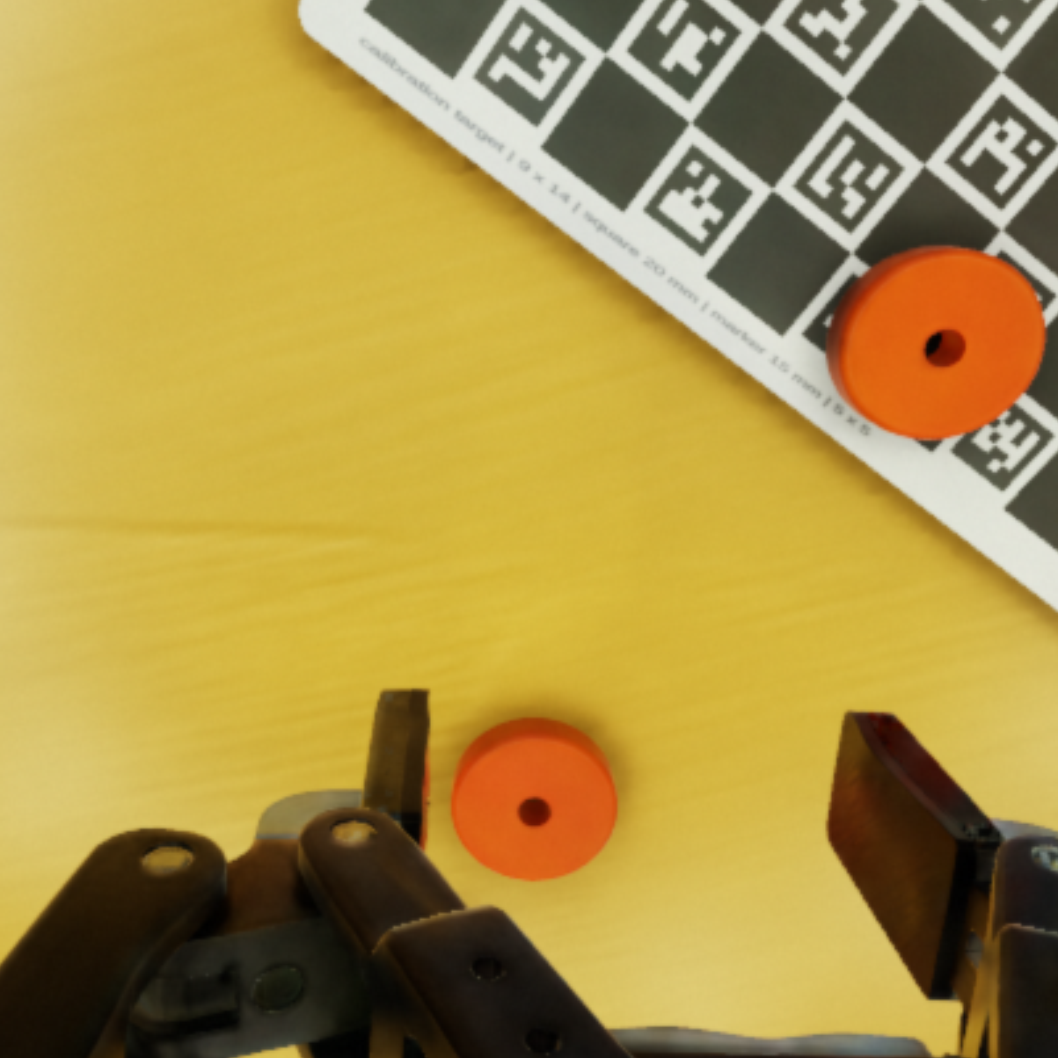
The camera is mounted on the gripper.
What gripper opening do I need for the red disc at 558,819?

3.6 centimetres

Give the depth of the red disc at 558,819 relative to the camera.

24.5 centimetres

